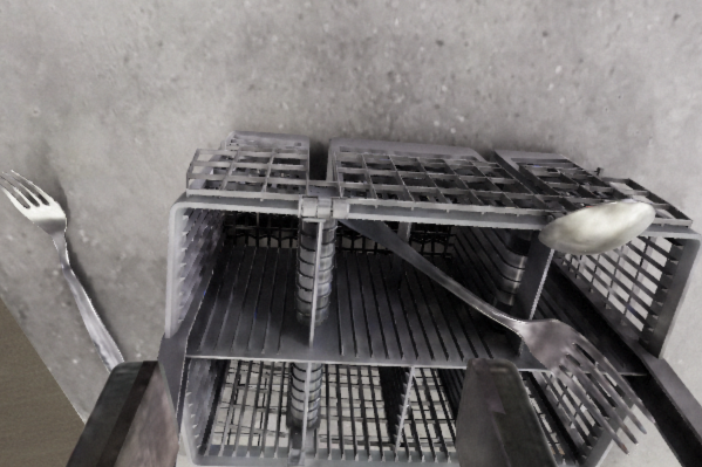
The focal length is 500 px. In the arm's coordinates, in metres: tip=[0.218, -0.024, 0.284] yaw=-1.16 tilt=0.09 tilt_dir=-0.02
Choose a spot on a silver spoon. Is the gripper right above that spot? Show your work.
Silver spoon: at (558, 235)
Spot straight below the gripper: (312, 112)
Error right in the image ~ 0.090 m
Error up in the image ~ -0.018 m
Image right, in the arm's axes = (cos(yaw), sin(yaw)) = (cos(-1.16), sin(-1.16)) = (0.399, -0.917)
Image up, in the arm's axes = (-sin(yaw), cos(yaw)) = (0.917, 0.399)
Move = error right * image right + error up * image up = 0.090 * (0.399, -0.917) + (-0.018) * (0.917, 0.399) = (0.019, -0.090) m
New position = tip + move = (0.218, -0.024) + (0.019, -0.090) = (0.237, -0.114) m
Distance to move = sqrt(0.019**2 + (-0.090)**2) = 0.092 m
Lined up (within 0.02 m)? 0.092 >= 0.02, so no
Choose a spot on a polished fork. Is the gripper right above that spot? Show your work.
Polished fork: at (549, 351)
Spot straight below the gripper: (312, 112)
Error right in the image ~ 0.106 m
Error up in the image ~ -0.083 m
Image right, in the arm's axes = (cos(yaw), sin(yaw)) = (cos(-1.16), sin(-1.16)) = (0.399, -0.917)
Image up, in the arm's axes = (-sin(yaw), cos(yaw)) = (0.917, 0.399)
Move = error right * image right + error up * image up = 0.106 * (0.399, -0.917) + (-0.083) * (0.917, 0.399) = (-0.034, -0.130) m
New position = tip + move = (0.218, -0.024) + (-0.034, -0.130) = (0.184, -0.154) m
Distance to move = sqrt((-0.034)**2 + (-0.130)**2) = 0.134 m
Lined up (within 0.02 m)? 0.134 >= 0.02, so no
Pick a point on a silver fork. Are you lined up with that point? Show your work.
Silver fork: at (58, 221)
Spot straight below the gripper: (312, 112)
Error right in the image ~ -0.161 m
Error up in the image ~ -0.066 m
Image right, in the arm's axes = (cos(yaw), sin(yaw)) = (cos(-1.16), sin(-1.16)) = (0.399, -0.917)
Image up, in the arm's axes = (-sin(yaw), cos(yaw)) = (0.917, 0.399)
Move = error right * image right + error up * image up = -0.161 * (0.399, -0.917) + (-0.066) * (0.917, 0.399) = (-0.125, 0.121) m
New position = tip + move = (0.218, -0.024) + (-0.125, 0.121) = (0.093, 0.097) m
Distance to move = sqrt((-0.125)**2 + 0.121**2) = 0.174 m
Lined up (within 0.02 m)? 0.174 >= 0.02, so no
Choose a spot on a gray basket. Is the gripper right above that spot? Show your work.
Gray basket: at (498, 247)
Spot straight below the gripper: (312, 112)
Error right in the image ~ 0.093 m
Error up in the image ~ -0.052 m
Image right, in the arm's axes = (cos(yaw), sin(yaw)) = (cos(-1.16), sin(-1.16)) = (0.399, -0.917)
Image up, in the arm's axes = (-sin(yaw), cos(yaw)) = (0.917, 0.399)
Move = error right * image right + error up * image up = 0.093 * (0.399, -0.917) + (-0.052) * (0.917, 0.399) = (-0.011, -0.106) m
New position = tip + move = (0.218, -0.024) + (-0.011, -0.106) = (0.207, -0.130) m
Distance to move = sqrt((-0.011)**2 + (-0.106)**2) = 0.107 m
Lined up (within 0.02 m)? 0.107 >= 0.02, so no
